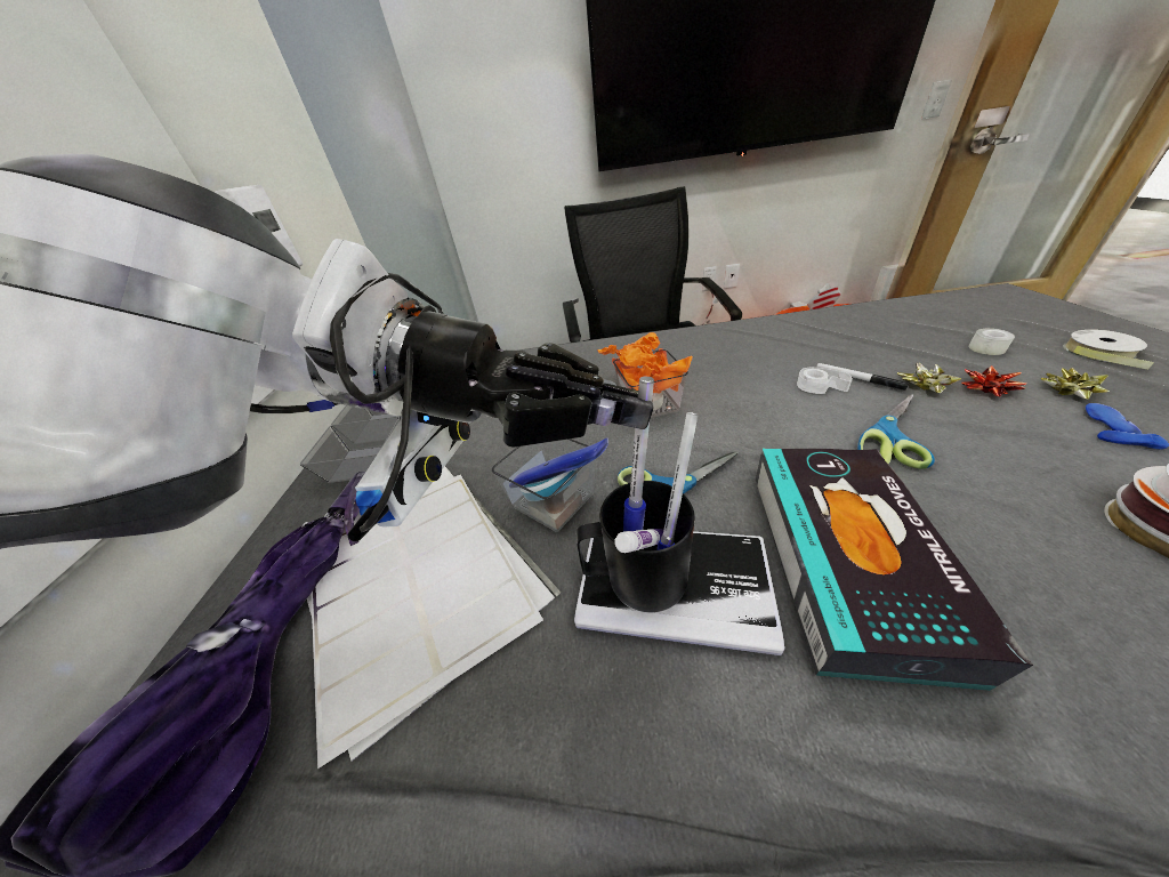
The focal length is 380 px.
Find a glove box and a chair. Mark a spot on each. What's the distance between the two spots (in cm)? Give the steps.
Glove box: at (873, 593), depth ≈ 32.1 cm
Chair: at (610, 260), depth ≈ 144.5 cm
Gap in the image plane ≈ 82.0 cm
Depth gap = 144.5 - 32.1 = 112.4 cm
Total distance = √(gap in the image plane² + depth gap²) = √(82.0² + 112.4²) = 139.1 cm
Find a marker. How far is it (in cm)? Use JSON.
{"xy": [634, 503], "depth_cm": 32.8}
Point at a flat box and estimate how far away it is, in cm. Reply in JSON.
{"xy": [749, 619], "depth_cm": 35.7}
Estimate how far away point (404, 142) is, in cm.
160.4
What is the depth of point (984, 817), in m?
0.255
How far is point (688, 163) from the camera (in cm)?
170.4
